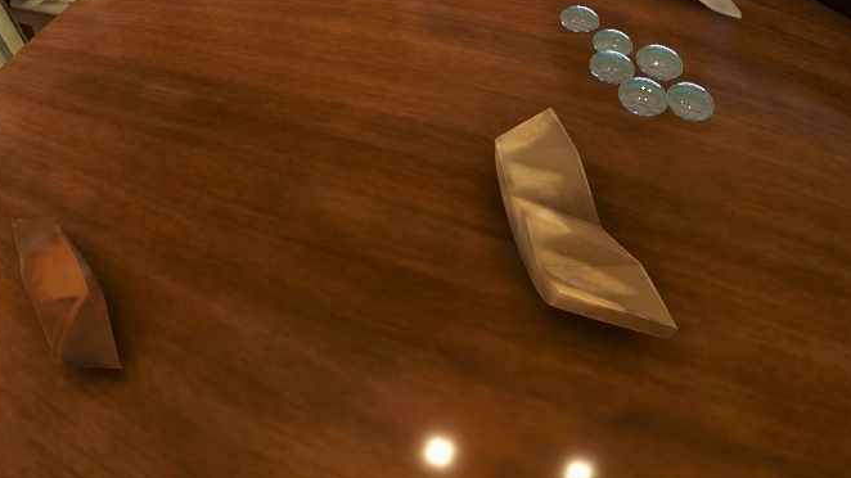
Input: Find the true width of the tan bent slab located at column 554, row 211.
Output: About 2.6 cm
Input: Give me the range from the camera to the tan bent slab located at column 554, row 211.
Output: About 16.4 cm
